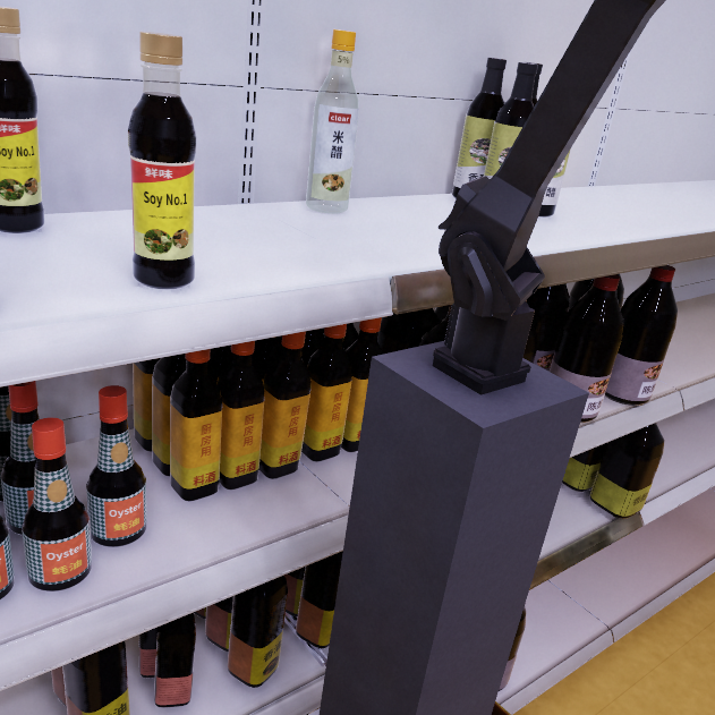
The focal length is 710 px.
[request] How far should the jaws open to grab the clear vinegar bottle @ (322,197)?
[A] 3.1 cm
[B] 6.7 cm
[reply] B
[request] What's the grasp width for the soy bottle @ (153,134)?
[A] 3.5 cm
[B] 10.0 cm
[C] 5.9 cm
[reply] C
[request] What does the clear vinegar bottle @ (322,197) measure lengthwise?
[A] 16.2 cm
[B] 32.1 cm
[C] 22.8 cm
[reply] C
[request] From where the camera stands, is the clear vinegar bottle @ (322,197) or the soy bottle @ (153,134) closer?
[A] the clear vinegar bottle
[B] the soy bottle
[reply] B
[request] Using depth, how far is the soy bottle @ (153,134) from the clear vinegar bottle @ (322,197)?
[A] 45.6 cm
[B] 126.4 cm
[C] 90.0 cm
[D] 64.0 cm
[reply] A
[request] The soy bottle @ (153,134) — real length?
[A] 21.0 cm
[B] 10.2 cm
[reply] A
